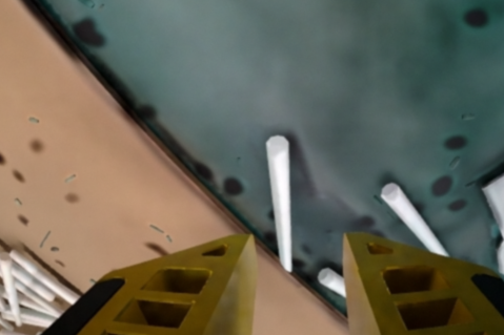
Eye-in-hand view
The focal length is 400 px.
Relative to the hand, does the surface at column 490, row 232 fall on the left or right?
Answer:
Right
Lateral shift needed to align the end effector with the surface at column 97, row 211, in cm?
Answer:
6.5 centimetres to the left
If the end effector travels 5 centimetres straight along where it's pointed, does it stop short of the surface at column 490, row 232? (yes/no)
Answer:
No
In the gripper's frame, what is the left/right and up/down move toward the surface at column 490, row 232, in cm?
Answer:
6.9 centimetres to the right / 2.2 centimetres down
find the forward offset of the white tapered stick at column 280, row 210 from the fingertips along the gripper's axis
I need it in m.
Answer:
0.019 metres
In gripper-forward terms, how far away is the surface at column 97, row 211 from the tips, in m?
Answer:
0.019 metres
